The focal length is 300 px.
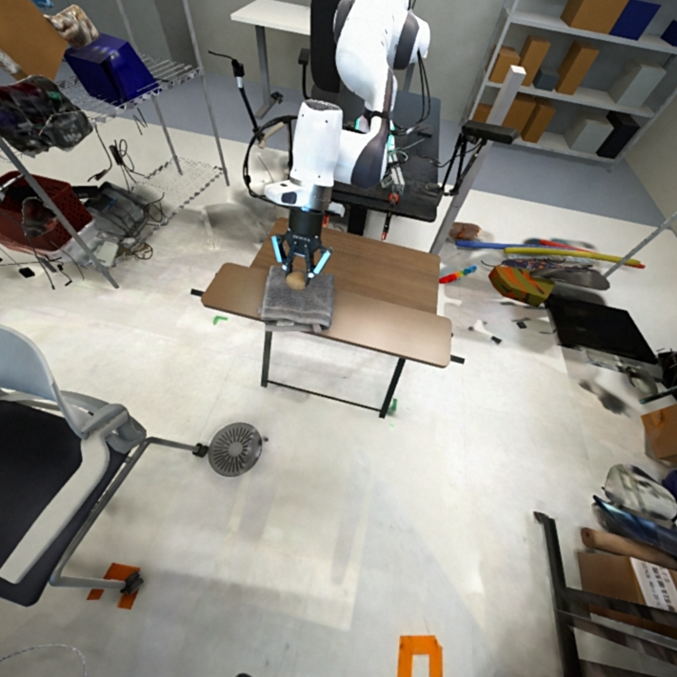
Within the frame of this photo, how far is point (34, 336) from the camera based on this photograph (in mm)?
1565

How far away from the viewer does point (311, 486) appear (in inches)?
51.25

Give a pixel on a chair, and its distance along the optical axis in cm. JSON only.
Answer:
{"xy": [20, 536], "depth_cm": 76.9}

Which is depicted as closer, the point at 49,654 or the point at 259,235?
the point at 49,654

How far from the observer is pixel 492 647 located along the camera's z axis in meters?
1.078

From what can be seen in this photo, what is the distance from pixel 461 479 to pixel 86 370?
1850mm

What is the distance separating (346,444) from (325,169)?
117.0 cm

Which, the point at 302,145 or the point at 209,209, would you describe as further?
the point at 209,209

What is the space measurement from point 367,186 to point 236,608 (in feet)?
4.640

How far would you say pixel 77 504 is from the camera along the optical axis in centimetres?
64.8

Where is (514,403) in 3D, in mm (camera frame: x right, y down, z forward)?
(940, 342, 1575)

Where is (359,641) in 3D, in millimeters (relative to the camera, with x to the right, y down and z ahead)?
(75, 1045, 1063)

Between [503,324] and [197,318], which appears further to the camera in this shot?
[503,324]

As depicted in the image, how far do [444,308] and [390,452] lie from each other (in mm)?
973

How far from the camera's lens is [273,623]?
3.519 ft

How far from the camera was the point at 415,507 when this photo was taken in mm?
1288

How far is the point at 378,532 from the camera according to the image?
1.231 m

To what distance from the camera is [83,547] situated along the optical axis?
1.145 meters
